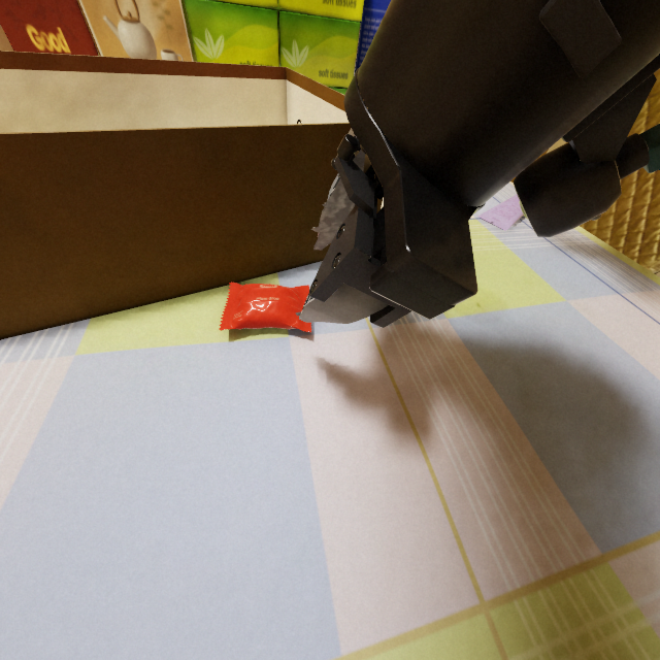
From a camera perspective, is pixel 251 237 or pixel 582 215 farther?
pixel 251 237

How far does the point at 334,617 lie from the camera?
116 millimetres

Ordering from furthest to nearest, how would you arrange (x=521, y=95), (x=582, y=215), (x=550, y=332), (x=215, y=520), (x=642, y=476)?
(x=550, y=332)
(x=642, y=476)
(x=215, y=520)
(x=582, y=215)
(x=521, y=95)

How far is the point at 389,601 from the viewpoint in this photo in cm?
12.1

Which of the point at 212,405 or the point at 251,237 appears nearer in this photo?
the point at 212,405

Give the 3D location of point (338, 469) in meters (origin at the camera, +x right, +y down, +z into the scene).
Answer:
(0.005, 0.082, 0.153)

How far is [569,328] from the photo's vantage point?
24.9 cm

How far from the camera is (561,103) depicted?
0.06 meters

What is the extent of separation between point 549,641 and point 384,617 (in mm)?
75

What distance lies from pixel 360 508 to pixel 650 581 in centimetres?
15.3

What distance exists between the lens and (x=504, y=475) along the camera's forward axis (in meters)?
0.16

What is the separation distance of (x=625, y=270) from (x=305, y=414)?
436 mm

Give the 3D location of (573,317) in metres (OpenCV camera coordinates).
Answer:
(0.244, -0.013, 0.260)

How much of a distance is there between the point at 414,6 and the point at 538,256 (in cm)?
35.9

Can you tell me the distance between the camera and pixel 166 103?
30.8cm

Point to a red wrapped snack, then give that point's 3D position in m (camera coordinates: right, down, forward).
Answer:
(269, 309), at (-0.046, -0.015, 0.198)

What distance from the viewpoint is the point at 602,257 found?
1.122ft

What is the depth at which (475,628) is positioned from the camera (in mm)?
118
